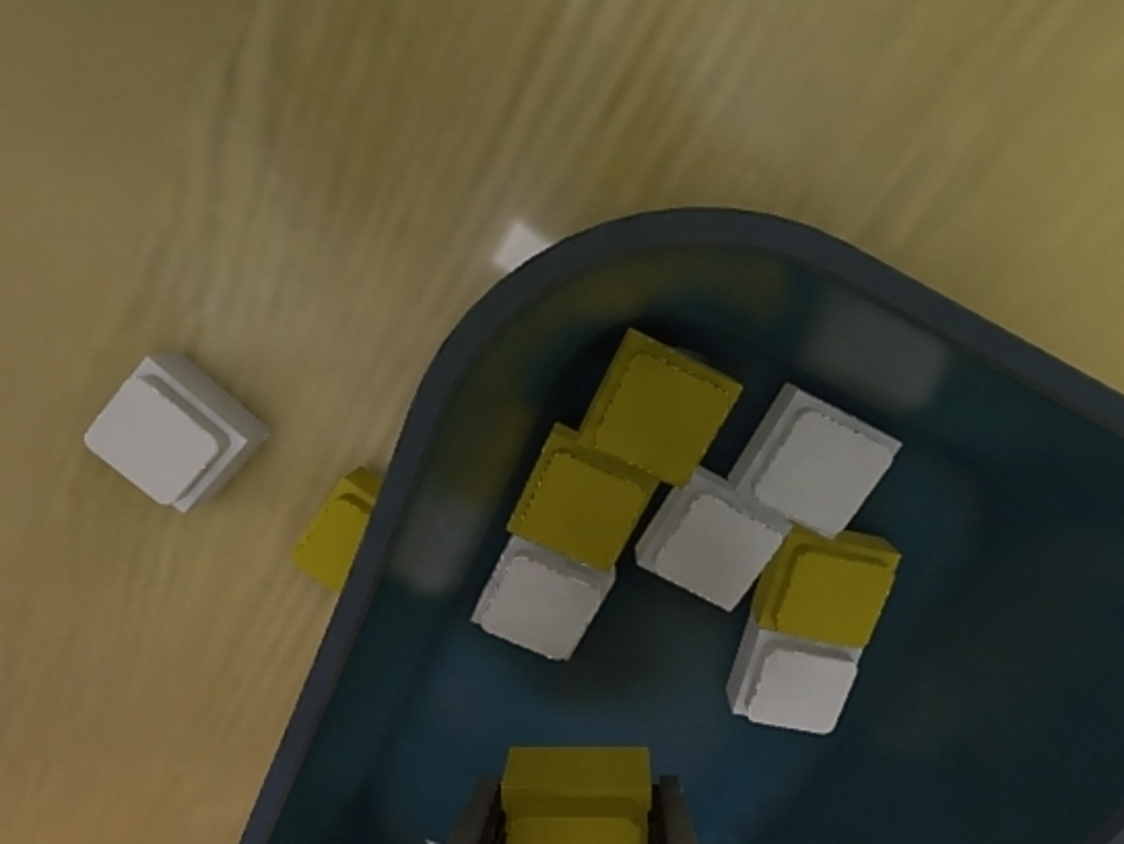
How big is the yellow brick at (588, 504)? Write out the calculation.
Actual size ≈ 3.2 cm
Opposite edges: (530, 475), (634, 527)
Apparent size = sqrt((634 - 530)^2 + (527 - 475)^2) = 116 px
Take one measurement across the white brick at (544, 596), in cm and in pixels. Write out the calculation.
Actual size ≈ 3.1 cm
Opposite edges: (490, 574), (593, 616)
Apparent size = sqrt((593 - 490)^2 + (616 - 574)^2) = 111 px
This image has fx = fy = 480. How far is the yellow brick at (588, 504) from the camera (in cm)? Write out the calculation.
Depth = focal length * actual size / apparent size = 480 * 3.2 / 116 = 13.2 cm
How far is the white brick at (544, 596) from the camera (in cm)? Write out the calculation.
Depth = focal length * actual size / apparent size = 480 * 3.1 / 111 = 13.4 cm
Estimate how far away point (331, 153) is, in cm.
11.8
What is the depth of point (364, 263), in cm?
12.5
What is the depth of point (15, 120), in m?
0.117
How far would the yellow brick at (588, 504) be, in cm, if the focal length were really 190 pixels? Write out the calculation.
Depth = focal length * actual size / apparent size = 190 * 3.2 / 116 = 5.2 cm
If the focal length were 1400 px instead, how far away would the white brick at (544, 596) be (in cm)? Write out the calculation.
Depth = focal length * actual size / apparent size = 1400 * 3.1 / 111 = 39.1 cm
